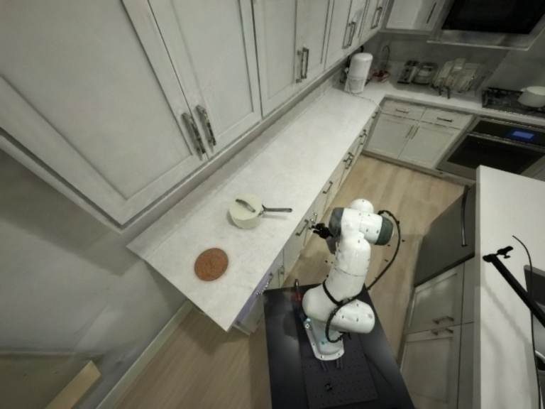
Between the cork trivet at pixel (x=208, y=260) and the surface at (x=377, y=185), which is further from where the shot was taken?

The surface at (x=377, y=185).

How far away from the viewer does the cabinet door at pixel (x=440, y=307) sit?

1265 mm.

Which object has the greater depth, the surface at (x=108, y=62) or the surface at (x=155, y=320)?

The surface at (x=155, y=320).

